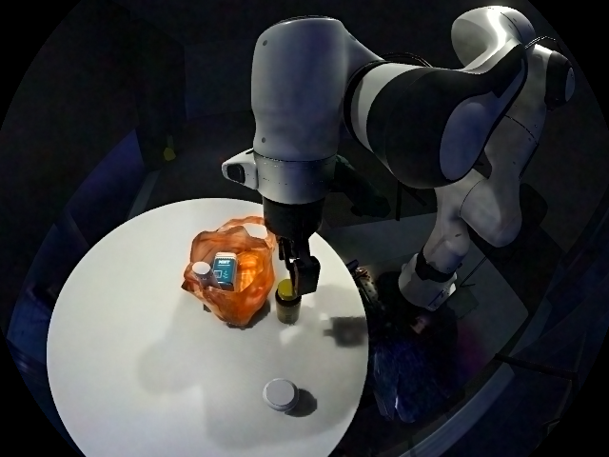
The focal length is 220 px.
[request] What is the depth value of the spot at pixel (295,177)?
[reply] Looking through the camera, the spot at pixel (295,177) is about 19.6cm away.
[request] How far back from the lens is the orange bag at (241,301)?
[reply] The orange bag at (241,301) lies at roughly 41.7cm from the camera.
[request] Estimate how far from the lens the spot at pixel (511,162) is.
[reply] The spot at pixel (511,162) has a depth from the camera of 27.9cm.
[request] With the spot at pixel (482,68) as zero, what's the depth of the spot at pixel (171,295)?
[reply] Relative to the camera, the spot at pixel (171,295) is deeper than the spot at pixel (482,68) by 35.5cm.
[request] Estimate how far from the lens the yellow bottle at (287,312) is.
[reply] Measured from the camera, the yellow bottle at (287,312) is 39.6cm away.
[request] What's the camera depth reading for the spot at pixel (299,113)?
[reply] The photo places the spot at pixel (299,113) at a depth of 15.8cm.
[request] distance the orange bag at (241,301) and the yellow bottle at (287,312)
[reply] The distance from the orange bag at (241,301) to the yellow bottle at (287,312) is 9.9cm.
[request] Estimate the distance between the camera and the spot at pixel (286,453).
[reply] From where the picture was taken, the spot at pixel (286,453) is about 23.2cm away.
